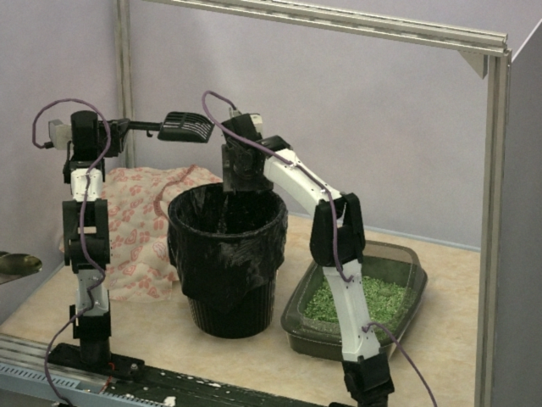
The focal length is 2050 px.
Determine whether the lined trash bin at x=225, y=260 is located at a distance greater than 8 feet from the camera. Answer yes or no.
Yes
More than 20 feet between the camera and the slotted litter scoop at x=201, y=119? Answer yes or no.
No
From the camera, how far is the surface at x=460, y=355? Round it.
14 feet
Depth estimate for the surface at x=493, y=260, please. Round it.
11 feet
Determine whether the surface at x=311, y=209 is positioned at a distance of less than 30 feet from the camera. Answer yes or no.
Yes
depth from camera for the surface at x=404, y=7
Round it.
15 feet
